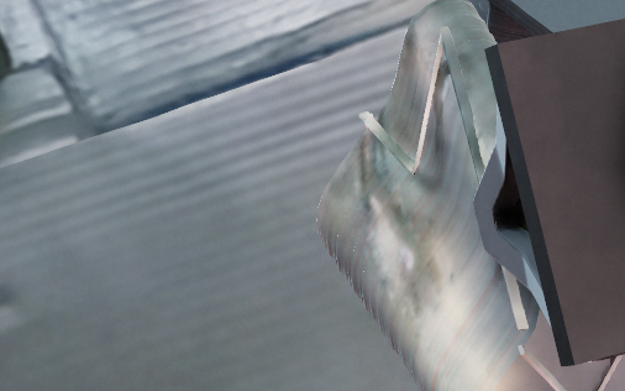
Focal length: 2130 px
Question: What's the depth of point (222, 194) in this frame?
Answer: Roughly 29.4 inches.

Question: What's nearer the camera in this picture, point (452, 227) or point (32, 371)?
Answer: Point (452, 227).

Question: i need the depth for point (466, 220)
Answer: Roughly 21.0 inches.

Question: Tell me how far it is between point (466, 220) and point (298, 21).
Answer: Roughly 10.9 inches.

Question: How much is the distance from point (108, 151) to point (32, 371)?
Answer: Roughly 3.7 inches.

Question: What is the depth value of point (108, 151)?
Answer: Roughly 30.0 inches.

Question: camera to point (298, 21) distance pls
Answer: Roughly 31.3 inches.

